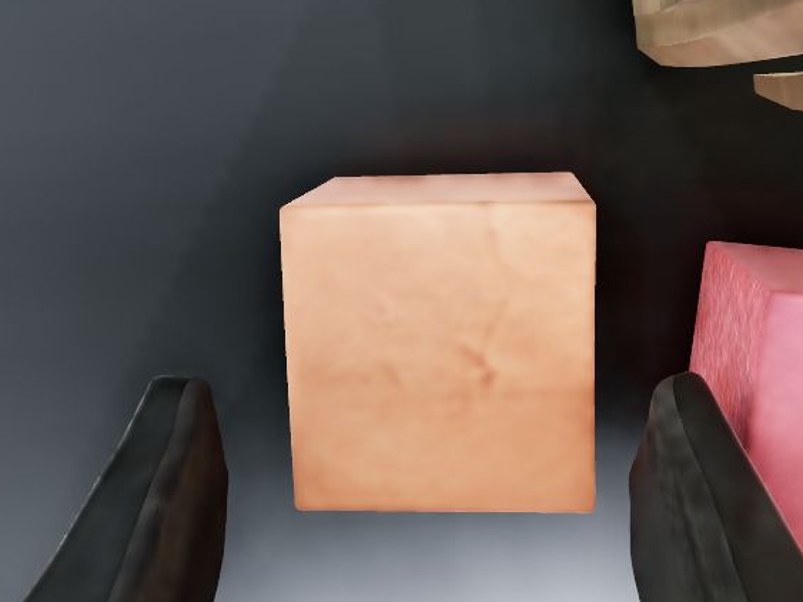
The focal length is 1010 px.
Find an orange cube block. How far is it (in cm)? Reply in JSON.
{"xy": [428, 321], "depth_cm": 11.0}
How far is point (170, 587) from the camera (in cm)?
10.2
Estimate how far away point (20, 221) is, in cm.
14.8
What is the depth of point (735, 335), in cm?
11.9
